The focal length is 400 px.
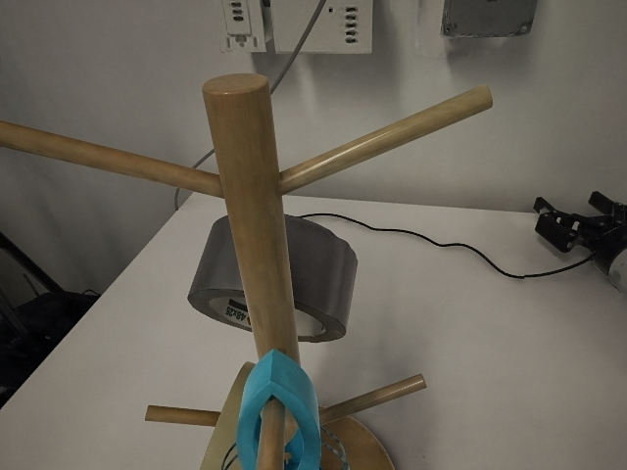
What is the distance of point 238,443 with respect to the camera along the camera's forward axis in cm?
16.1

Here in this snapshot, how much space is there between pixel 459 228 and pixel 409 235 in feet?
0.27

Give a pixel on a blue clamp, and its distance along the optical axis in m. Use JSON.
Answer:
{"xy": [285, 388], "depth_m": 0.155}

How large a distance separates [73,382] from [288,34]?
0.49 m

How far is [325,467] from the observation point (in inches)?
13.82

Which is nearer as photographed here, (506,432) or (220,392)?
(506,432)

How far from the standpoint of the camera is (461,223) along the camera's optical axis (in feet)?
2.14

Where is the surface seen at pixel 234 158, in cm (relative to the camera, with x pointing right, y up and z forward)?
(-2.7, 2.7, 14.0)

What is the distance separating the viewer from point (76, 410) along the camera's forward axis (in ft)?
1.39

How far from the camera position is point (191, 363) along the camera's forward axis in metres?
0.46

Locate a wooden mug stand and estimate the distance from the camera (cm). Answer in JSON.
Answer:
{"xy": [226, 103], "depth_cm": 12.9}

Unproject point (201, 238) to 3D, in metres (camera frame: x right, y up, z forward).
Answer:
(-0.182, -0.006, 0.658)

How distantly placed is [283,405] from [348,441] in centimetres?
24.8

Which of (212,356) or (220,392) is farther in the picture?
(212,356)

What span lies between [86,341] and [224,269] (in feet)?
1.23

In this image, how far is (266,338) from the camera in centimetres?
19.8

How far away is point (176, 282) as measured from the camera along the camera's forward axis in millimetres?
575

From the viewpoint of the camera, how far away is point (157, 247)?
64.5 cm
